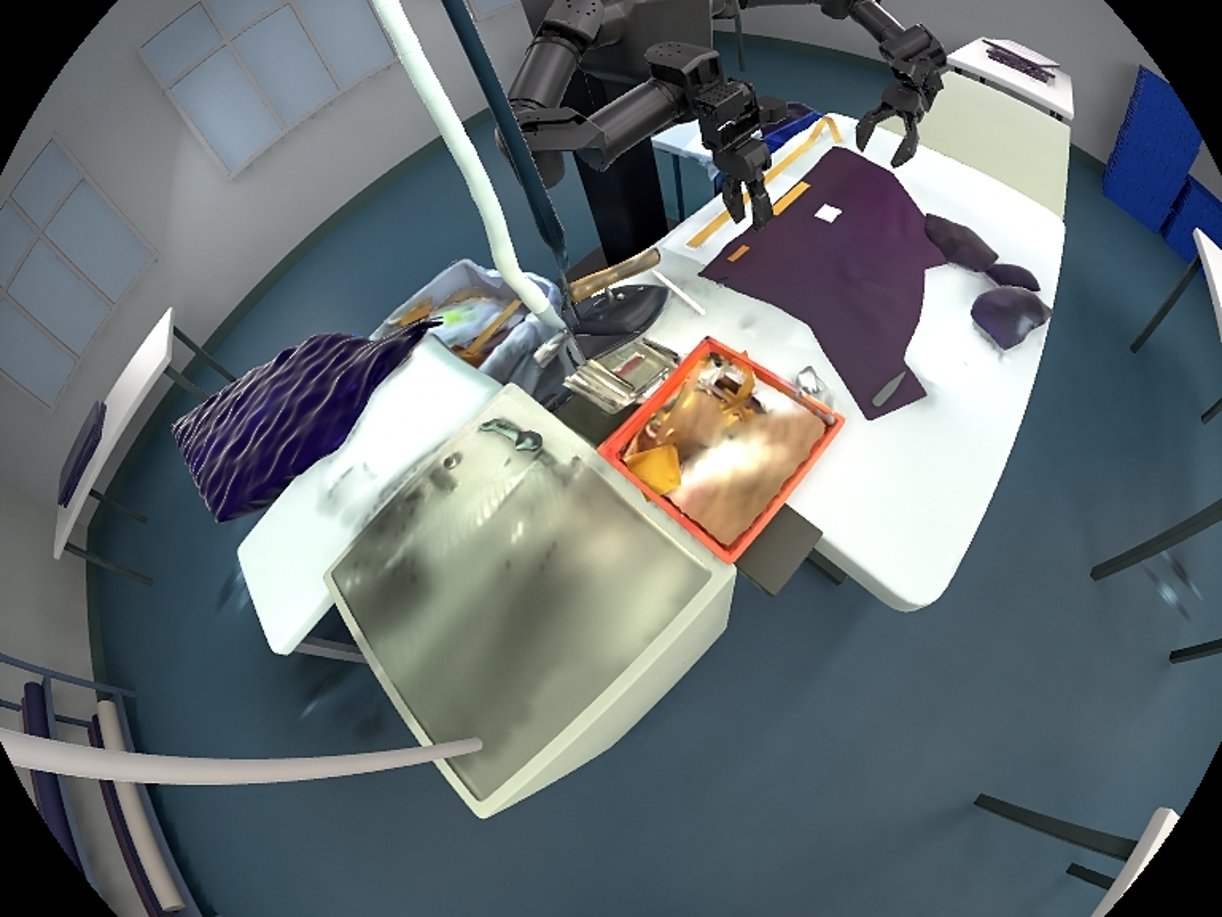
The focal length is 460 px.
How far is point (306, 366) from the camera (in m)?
1.011
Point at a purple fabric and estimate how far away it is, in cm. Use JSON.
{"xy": [860, 276], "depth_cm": 72.5}
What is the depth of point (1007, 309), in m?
0.604
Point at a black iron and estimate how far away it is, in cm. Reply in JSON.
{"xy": [619, 317], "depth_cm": 75.2}
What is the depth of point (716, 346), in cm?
70.3
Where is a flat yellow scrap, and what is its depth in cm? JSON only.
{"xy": [662, 465], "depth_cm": 63.4}
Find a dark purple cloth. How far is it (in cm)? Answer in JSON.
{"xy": [279, 438], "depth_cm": 87.4}
